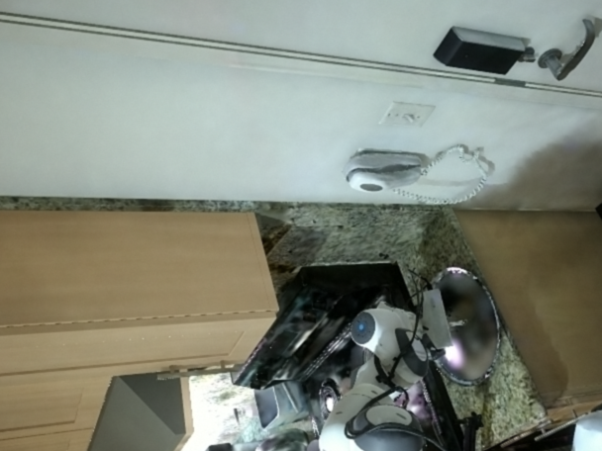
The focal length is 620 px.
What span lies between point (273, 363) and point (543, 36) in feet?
4.532

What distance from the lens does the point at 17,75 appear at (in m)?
1.032

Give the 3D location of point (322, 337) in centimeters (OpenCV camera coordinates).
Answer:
(7.3, 38.7, 213.3)

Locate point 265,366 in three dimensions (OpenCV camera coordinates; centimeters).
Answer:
(-12.5, 50.1, 219.5)

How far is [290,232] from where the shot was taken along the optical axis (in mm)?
1646

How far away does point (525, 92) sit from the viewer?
1.417m

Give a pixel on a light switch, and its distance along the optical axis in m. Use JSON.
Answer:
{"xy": [423, 114], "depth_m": 1.394}

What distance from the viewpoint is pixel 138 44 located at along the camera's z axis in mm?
1032

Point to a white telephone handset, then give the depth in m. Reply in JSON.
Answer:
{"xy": [391, 183], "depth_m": 1.448}

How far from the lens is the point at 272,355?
6.967 feet

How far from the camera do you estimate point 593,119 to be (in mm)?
1598

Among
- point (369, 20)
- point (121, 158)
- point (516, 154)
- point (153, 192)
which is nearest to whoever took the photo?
point (369, 20)

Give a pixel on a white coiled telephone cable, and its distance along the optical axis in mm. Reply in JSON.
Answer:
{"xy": [459, 148], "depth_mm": 1530}

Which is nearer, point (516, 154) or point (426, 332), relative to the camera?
point (426, 332)

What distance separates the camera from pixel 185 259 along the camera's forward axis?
1367 millimetres

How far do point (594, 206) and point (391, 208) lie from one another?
31.10 inches

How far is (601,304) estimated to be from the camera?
1.796 metres

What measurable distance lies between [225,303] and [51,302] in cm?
35.3

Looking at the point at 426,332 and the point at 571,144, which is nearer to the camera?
the point at 426,332

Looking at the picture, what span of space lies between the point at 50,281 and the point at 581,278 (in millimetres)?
1455
